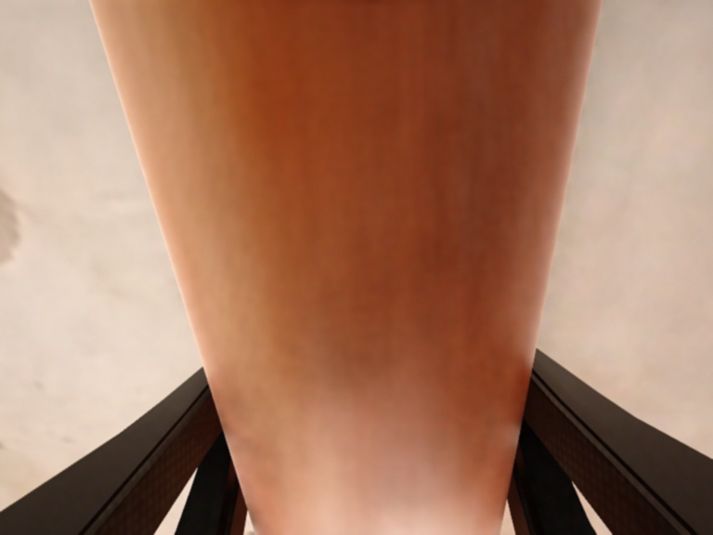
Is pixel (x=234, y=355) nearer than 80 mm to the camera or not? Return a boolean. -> True
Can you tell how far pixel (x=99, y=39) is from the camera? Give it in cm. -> About 10.9 cm.
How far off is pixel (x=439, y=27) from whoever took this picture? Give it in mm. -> About 30 mm.
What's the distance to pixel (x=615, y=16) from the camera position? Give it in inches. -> About 3.9 in.
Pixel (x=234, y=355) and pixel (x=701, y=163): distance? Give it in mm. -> About 130 mm.
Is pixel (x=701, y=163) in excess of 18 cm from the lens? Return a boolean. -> False
